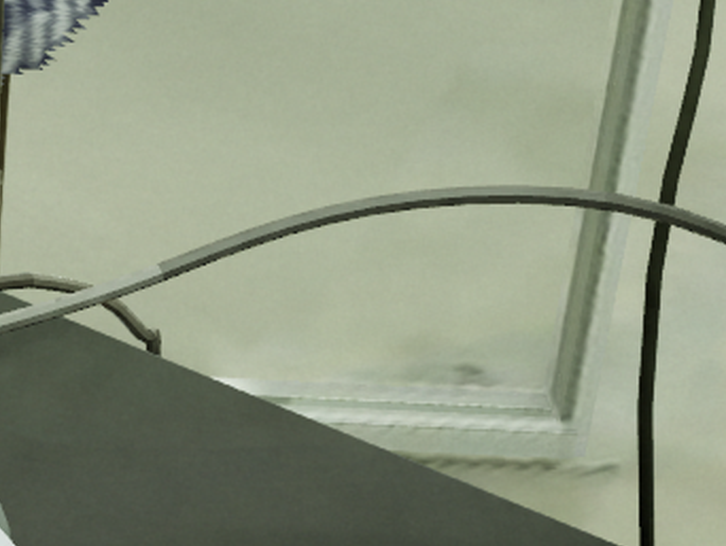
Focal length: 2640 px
- Work out how far the point at (266, 493) is from the camera's viewpoint.
A. 49.1 cm
B. 74.8 cm
- B
- Work out how far the point at (283, 489) is from the camera's viewpoint.
A. 158.0 cm
B. 75.1 cm
C. 332.2 cm
D. 35.7 cm
- B
- Work out how far the point at (7, 394) is from the camera's viewpoint.
A. 78.0 cm
B. 155.6 cm
- A
- Work out how far the point at (601, 483) is from the camera's viewpoint.
A. 122.1 cm
B. 250.6 cm
- B
- Work out how far the point at (654, 245) is from the camera's viewpoint.
A. 71.6 cm
B. 223.7 cm
C. 126.6 cm
- A
